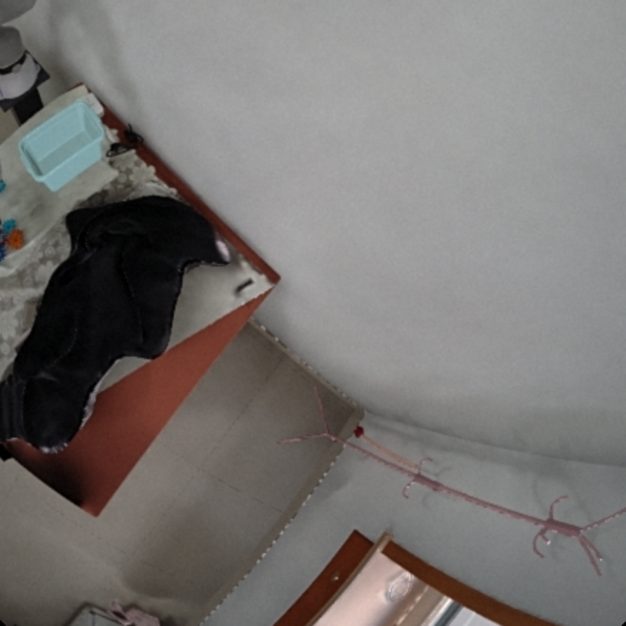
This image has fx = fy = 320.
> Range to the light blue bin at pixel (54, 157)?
About 62.1cm.
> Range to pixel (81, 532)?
About 116.6cm.
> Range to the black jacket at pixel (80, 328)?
About 55.9cm.
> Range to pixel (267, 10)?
About 27.3cm.
